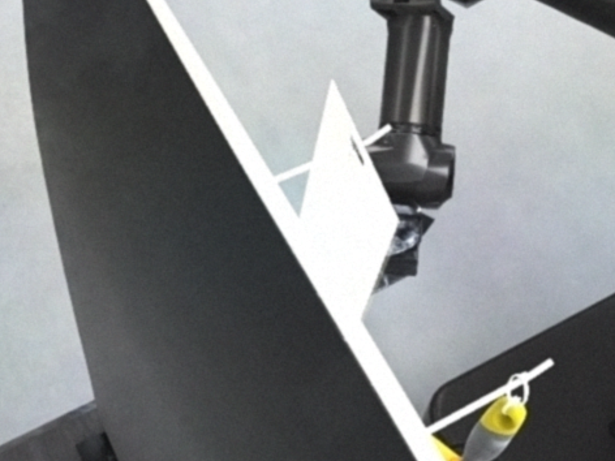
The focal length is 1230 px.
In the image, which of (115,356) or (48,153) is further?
(115,356)

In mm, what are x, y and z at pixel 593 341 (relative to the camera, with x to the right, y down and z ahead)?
(545, 212, 2356)

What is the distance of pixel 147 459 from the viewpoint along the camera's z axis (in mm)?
1240

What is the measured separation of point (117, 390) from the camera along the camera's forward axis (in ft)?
4.075

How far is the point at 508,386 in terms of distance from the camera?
2.225ft

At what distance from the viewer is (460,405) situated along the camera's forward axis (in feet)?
7.453

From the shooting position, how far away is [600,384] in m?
2.315

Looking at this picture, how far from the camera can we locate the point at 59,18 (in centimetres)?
82.2

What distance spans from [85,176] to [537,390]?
1.546 m

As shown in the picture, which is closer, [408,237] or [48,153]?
[48,153]

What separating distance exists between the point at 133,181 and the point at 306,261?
20.2cm

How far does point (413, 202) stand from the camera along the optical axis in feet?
4.617

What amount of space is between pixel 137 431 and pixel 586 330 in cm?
134.0

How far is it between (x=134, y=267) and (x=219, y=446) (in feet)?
0.457

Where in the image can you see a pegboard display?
[201,207]

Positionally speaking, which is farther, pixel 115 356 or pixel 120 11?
pixel 115 356

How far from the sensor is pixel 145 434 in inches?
46.10

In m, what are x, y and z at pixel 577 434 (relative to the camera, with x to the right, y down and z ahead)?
(0.496, 0.374, 2.265)
